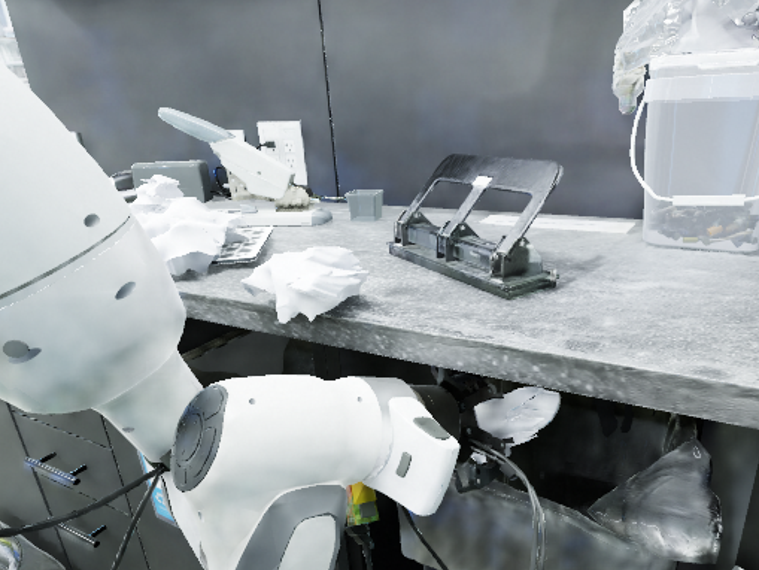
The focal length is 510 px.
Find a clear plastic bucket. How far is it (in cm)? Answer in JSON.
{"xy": [735, 121], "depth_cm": 63.6}
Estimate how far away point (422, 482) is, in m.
0.394
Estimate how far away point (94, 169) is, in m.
0.253
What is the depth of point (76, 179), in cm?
23.7
